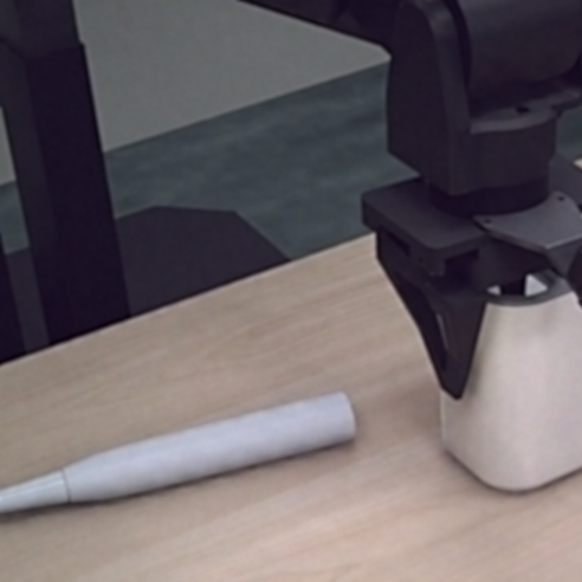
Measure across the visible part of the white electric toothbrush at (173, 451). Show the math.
Actual span: about 2.4 cm
Opposite edges: (169, 434), (181, 481)
Span in pixels = sqrt((181 - 169)^2 + (481 - 434)^2) = 49 px
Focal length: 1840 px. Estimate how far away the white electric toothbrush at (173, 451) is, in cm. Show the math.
Distance = focal length * actual span / span in pixels = 1840 * 2.4 / 49 = 90.1 cm
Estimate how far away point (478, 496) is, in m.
0.905
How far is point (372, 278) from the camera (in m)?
1.072
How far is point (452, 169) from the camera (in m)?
0.785
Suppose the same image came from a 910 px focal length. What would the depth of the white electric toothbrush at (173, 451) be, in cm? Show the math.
Distance = focal length * actual span / span in pixels = 910 * 2.4 / 49 = 44.6 cm
